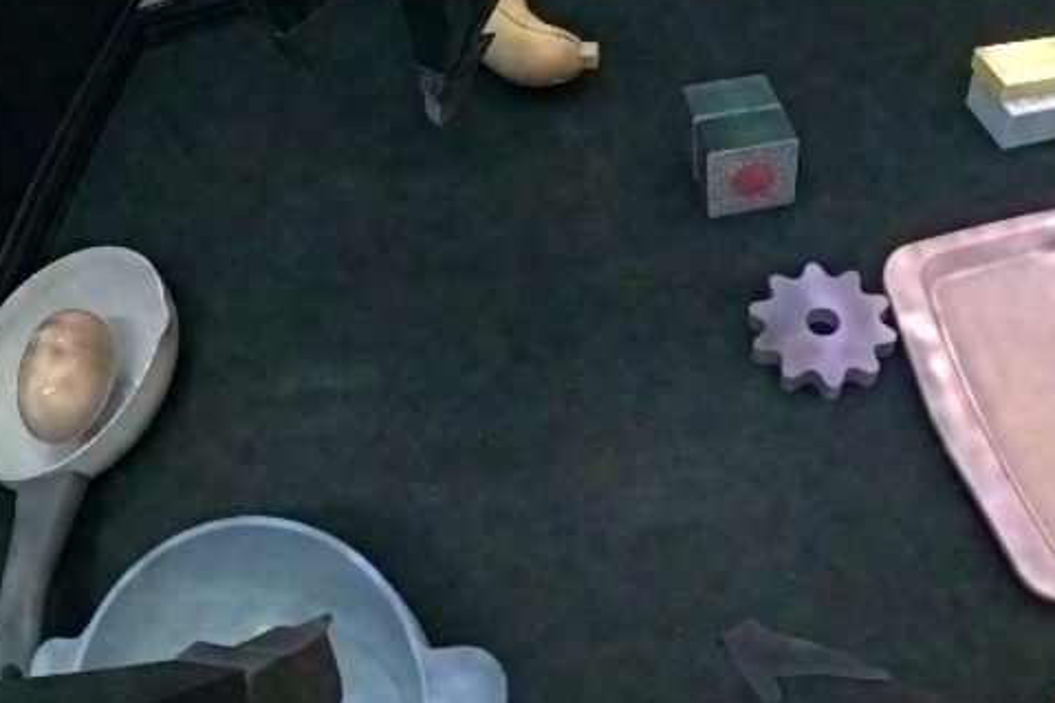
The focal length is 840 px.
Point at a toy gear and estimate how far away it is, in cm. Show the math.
Pixel: (807, 358)
Edge pixels: (749, 317), (893, 344)
Apparent size = sqrt((893 - 749)**2 + (344 - 317)**2) = 147 px
Physical size ~ 5.4 cm
Depth = focal length * physical size / apparent size = 840 * 5.4 / 147 = 30.9 cm
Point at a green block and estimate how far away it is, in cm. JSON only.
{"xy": [749, 144], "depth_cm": 31.0}
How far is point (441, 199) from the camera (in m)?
0.36
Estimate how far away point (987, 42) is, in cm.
39.4
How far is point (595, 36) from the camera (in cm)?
41.8
